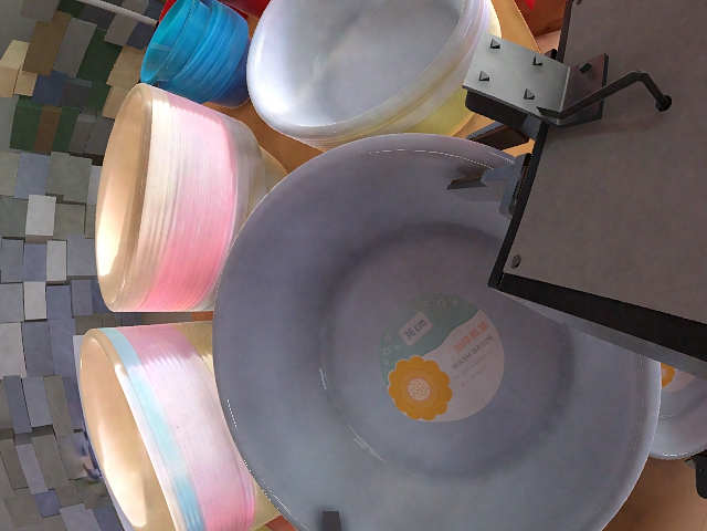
The range from the camera to the surface at (x=232, y=315) is 30.6cm.
The estimated depth of the surface at (x=570, y=363) from the camera is 23.6cm.
The camera is separated from the surface at (x=149, y=112) by 34.0cm.
From the lens, the surface at (x=360, y=261) is about 35.4cm away.
The camera is separated from the surface at (x=663, y=330) by 4.2cm.
In this image, the depth of the surface at (x=404, y=49) is roughly 39.5cm.
